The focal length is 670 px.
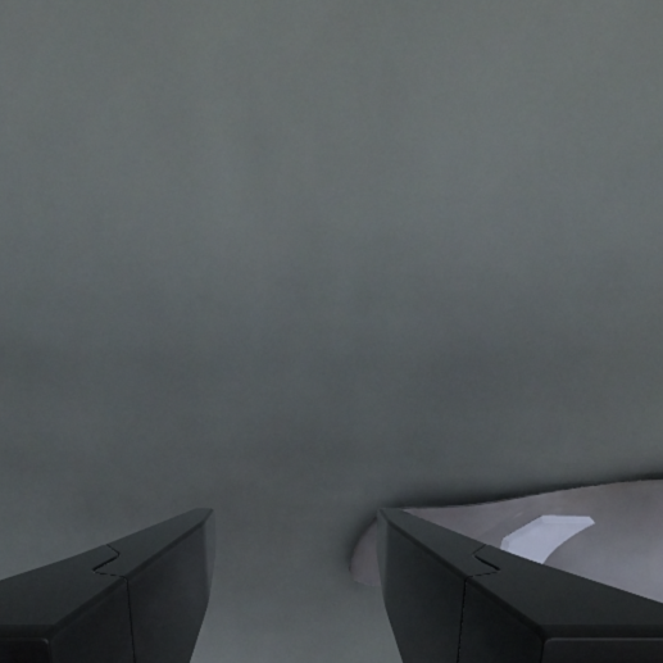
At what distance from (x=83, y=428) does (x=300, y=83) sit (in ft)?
0.334

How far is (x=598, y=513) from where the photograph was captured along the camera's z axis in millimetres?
184

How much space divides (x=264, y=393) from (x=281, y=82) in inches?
2.86

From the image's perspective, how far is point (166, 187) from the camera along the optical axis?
0.140 m

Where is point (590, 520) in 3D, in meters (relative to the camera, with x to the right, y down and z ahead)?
(0.071, 0.052, 0.185)

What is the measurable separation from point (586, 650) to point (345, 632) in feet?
0.549

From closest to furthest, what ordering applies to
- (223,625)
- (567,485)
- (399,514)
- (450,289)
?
(399,514)
(450,289)
(567,485)
(223,625)

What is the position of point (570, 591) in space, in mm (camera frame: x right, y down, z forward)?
(28, 31, 79)

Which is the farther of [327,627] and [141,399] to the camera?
[327,627]

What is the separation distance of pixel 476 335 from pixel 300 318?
0.136 ft

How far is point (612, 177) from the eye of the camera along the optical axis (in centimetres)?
14.2

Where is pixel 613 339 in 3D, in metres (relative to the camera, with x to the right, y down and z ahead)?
(0.066, 0.002, 0.161)

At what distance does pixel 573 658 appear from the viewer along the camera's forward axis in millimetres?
66

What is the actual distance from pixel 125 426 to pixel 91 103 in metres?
0.080

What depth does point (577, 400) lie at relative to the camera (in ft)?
0.558

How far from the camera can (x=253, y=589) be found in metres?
0.205

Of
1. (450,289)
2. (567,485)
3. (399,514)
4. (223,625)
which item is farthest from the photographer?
(223,625)

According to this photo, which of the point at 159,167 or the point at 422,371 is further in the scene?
the point at 422,371

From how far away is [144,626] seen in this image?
8.9cm

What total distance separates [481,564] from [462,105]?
0.086m

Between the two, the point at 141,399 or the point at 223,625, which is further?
the point at 223,625

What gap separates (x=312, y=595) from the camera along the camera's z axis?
0.207m

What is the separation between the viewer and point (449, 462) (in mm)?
180
